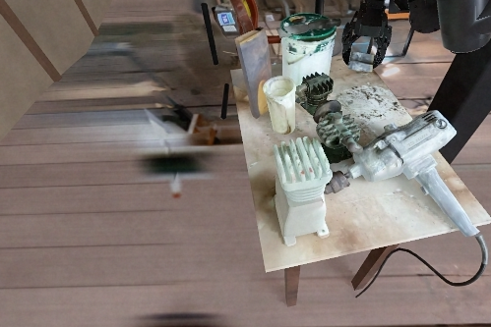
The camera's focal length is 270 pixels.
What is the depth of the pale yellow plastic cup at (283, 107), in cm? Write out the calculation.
Real span: about 18.5 cm
Endpoints: (276, 76), (290, 133)
Apparent span = sqrt((290 - 276)^2 + (133 - 76)^2) = 59 px
Distance from the camera = focal length * real span / apparent span = 270 * 18.5 / 59 = 84.7 cm
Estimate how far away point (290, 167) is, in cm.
47.6
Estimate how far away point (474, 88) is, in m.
0.928
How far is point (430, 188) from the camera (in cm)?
66.1
